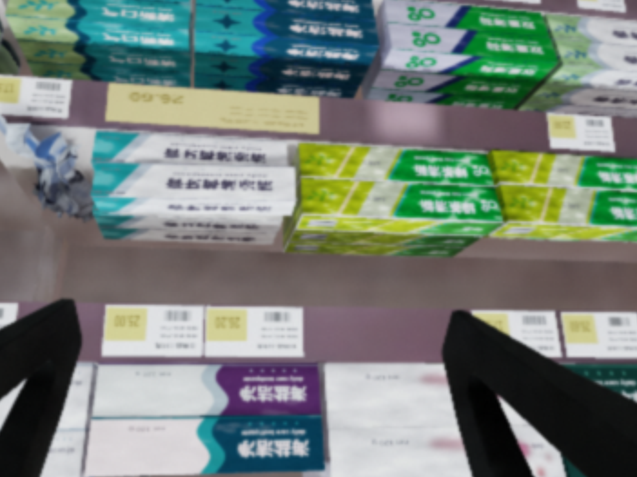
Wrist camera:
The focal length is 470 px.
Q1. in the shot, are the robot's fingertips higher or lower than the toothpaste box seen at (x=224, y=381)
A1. higher

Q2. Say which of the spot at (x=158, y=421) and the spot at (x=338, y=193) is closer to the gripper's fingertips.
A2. the spot at (x=158, y=421)

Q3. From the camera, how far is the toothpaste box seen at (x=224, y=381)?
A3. 16.3 inches

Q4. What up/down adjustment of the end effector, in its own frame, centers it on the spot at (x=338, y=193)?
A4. down: 5.6 inches

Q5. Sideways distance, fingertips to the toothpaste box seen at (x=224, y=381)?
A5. left: 1.5 inches

